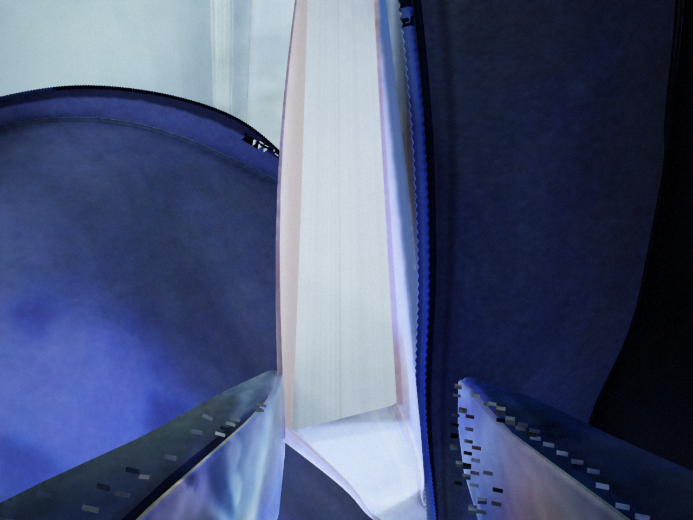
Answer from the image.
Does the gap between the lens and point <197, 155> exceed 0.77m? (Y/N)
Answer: N.
